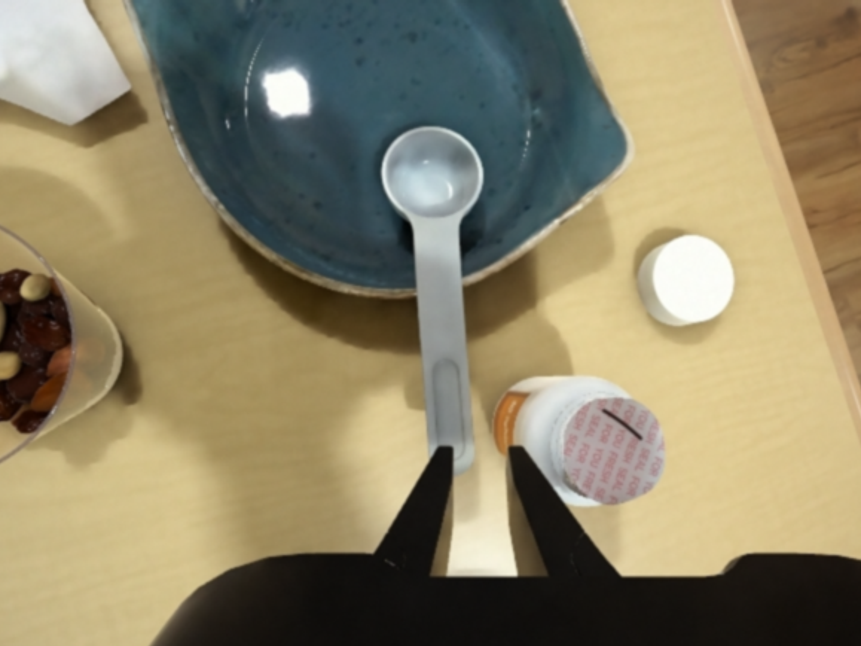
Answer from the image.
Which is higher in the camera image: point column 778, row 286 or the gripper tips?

Point column 778, row 286

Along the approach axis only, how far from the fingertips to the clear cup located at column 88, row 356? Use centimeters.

Approx. 5.3 cm

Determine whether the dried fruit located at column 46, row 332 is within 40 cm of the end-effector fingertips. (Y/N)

Y

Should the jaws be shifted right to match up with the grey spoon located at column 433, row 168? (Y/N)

N

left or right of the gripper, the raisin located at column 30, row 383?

Left

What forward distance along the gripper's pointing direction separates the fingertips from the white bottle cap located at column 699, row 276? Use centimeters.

Approx. 13.6 cm

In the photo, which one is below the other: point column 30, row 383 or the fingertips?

The fingertips

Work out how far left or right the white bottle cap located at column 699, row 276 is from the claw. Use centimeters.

11.5 cm to the right

